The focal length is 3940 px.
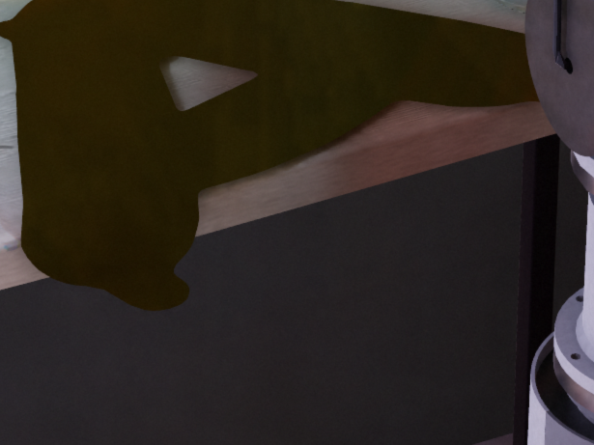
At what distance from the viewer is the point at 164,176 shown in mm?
2533

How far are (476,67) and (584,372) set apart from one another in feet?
1.058

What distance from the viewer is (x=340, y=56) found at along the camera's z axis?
2650 mm

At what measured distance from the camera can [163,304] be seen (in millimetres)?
2411

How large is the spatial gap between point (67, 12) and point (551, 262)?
0.820m

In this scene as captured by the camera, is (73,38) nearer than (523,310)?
Yes

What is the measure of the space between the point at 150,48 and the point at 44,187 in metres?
0.181

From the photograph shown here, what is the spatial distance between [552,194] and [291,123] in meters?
0.827

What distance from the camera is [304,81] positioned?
262.5 centimetres

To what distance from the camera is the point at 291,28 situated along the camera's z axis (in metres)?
2.683

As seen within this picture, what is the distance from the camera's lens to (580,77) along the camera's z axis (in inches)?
88.82

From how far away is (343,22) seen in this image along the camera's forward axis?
268.7 centimetres

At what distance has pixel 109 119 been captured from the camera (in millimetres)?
2594

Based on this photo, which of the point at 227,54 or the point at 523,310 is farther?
the point at 523,310

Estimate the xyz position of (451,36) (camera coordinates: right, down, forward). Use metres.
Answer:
(0.105, -0.126, 2.667)

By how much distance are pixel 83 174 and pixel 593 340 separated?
0.365 m

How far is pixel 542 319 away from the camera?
3.448 meters

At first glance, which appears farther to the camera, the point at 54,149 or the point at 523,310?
the point at 523,310

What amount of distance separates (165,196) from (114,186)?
0.117 ft

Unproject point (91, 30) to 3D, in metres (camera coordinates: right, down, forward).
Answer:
(-0.140, -0.131, 2.691)

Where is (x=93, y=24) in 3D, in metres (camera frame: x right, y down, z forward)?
(-0.139, -0.135, 2.697)
